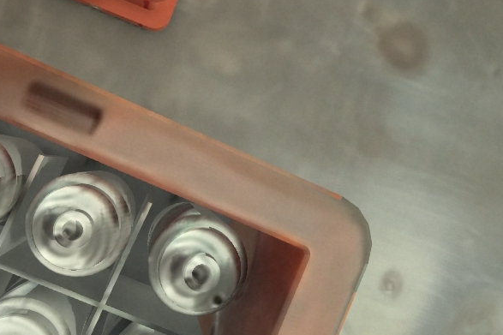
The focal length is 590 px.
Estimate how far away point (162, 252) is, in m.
0.22
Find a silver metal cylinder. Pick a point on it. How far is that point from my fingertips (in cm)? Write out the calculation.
Where the fingertips would meet: at (225, 124), depth ≈ 7.7 cm
Silver metal cylinder: at (75, 224), depth ≈ 20.9 cm
Forward = object depth - fingertip depth = 20.9 - 7.7 = 13.2 cm
Right of the fingertips ≈ -5.5 cm
Down from the fingertips ≈ 2.8 cm
Distance = sqrt(forward^2 + right^2 + down^2) = sqrt(13.2^2 + (-5.5)^2 + 2.8^2) = 14.6 cm
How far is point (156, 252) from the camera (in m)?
0.22
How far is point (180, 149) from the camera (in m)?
0.17
